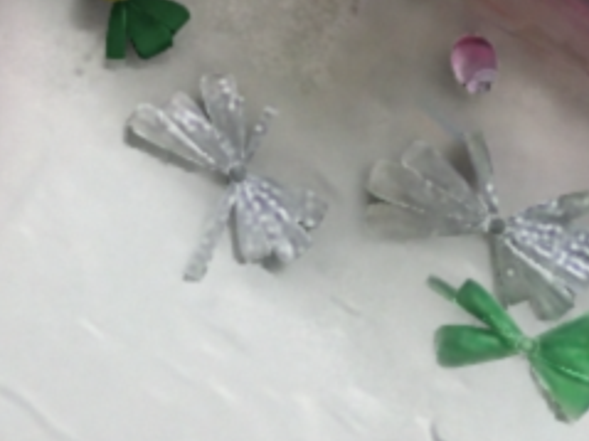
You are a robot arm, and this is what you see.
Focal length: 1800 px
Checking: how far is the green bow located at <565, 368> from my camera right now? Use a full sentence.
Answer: The green bow located at <565, 368> has a depth from the camera of 30.9 cm.
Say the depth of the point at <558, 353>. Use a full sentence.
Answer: The camera sees the point at <558, 353> at a depth of 30.9 cm.
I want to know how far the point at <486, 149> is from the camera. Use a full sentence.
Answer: In camera coordinates, the point at <486, 149> has a depth of 31.3 cm.
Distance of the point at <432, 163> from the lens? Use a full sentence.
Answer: The point at <432, 163> lies at roughly 31.2 cm from the camera.
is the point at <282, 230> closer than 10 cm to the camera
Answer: No
